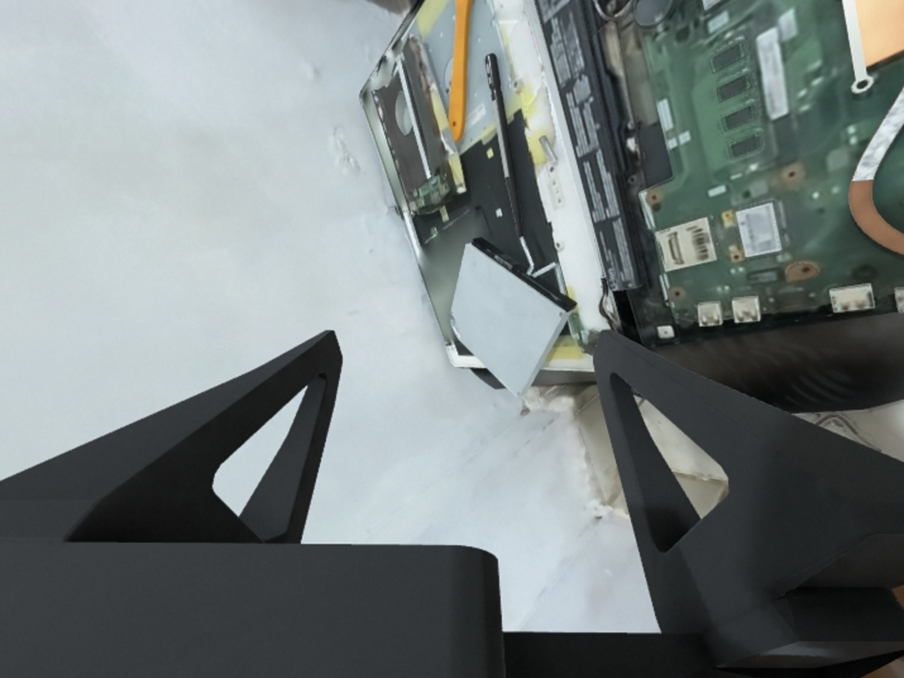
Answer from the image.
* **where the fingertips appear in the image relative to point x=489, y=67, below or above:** below
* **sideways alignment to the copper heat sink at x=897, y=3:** right: 0.167 meters
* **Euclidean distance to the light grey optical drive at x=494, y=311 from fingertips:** 0.229 meters
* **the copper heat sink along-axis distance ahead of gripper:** 0.098 meters
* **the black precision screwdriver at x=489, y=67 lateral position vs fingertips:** right: 0.018 meters
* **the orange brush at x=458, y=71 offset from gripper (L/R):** left: 0.007 meters
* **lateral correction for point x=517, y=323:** right
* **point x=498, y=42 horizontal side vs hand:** right
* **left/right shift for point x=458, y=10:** left: 0.007 meters
